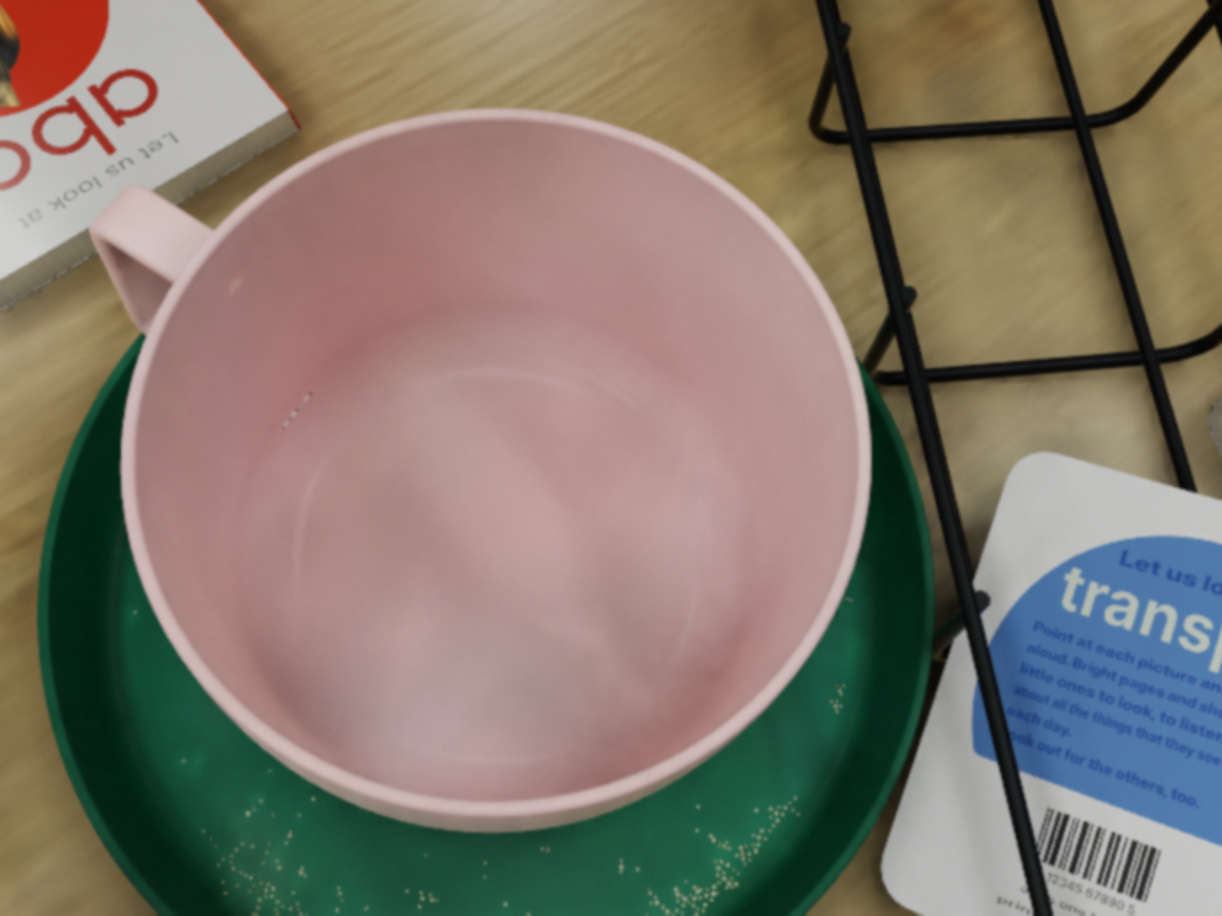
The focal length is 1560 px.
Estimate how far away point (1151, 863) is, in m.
0.305
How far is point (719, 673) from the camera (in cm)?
32.3
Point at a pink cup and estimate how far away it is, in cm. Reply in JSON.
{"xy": [509, 388], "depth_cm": 35.3}
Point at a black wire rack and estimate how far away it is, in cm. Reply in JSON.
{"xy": [890, 262], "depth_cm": 32.8}
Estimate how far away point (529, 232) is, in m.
0.324
